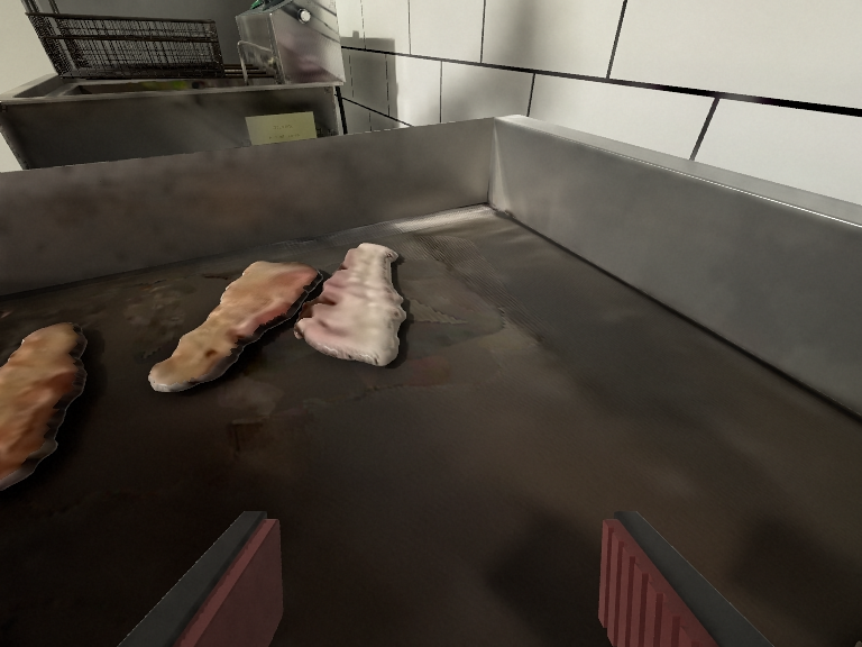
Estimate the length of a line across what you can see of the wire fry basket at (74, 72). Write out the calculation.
Physical size ~ 8.0 cm
Opposite edges: (120, 77), (127, 17)
Apparent size = sqrt((127 - 120)**2 + (77 - 17)**2) = 60 px
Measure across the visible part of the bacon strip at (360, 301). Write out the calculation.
Physical size ~ 5.6 cm
Opposite edges: (321, 293), (406, 312)
Apparent size = sqrt((406 - 321)**2 + (312 - 293)**2) = 87 px
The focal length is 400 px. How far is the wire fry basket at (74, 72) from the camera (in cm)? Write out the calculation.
Distance from the camera = focal length * physical size / apparent size = 400 * 8.0 / 60 = 53.3 cm
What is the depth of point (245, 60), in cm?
107.8
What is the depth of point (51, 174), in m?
0.244
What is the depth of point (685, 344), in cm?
22.4
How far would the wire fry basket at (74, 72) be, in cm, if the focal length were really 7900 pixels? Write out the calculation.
Distance from the camera = focal length * physical size / apparent size = 7900 * 8.0 / 60 = 1053.3 cm
